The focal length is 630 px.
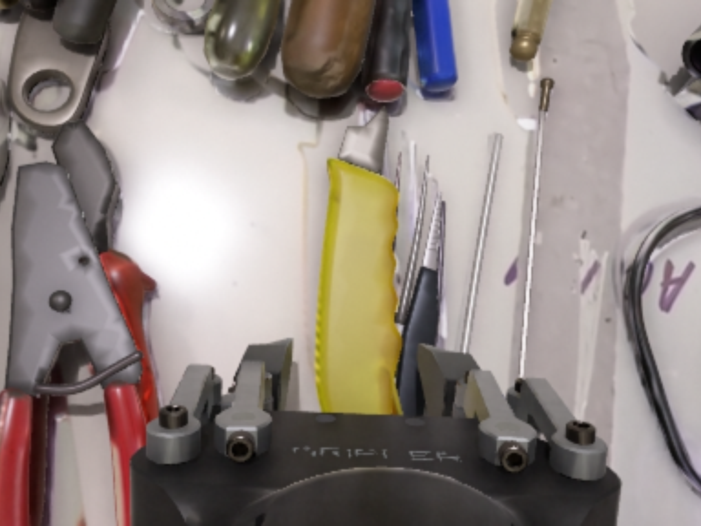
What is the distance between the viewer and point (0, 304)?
239 millimetres

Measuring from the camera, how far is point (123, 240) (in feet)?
0.825

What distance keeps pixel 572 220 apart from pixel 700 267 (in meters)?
0.064

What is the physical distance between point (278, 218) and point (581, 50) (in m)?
0.170

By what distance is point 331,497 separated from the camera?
86 mm

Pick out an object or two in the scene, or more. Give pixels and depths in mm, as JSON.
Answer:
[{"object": "yellow clear handled screwdriver", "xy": [532, 35], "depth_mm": 286}, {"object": "blue tool handle", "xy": [442, 50], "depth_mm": 273}, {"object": "red handled pliers", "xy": [77, 289], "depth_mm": 225}, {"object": "green handled screwdriver", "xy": [234, 22], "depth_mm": 249}]

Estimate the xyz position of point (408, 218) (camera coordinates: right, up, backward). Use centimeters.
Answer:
(2.5, 1.9, -27.2)

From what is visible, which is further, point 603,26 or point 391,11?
point 603,26

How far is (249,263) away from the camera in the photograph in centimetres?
25.7

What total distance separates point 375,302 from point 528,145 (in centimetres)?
10.9

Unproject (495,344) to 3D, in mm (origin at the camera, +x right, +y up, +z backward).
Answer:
(61, -34, -266)

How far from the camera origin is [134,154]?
10.22 inches

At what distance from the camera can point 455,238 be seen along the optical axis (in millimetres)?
274

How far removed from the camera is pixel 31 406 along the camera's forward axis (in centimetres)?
21.4

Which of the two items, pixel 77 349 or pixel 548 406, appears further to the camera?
pixel 77 349

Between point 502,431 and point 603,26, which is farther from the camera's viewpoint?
point 603,26

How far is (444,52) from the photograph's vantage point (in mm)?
273

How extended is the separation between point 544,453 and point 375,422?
0.036 metres
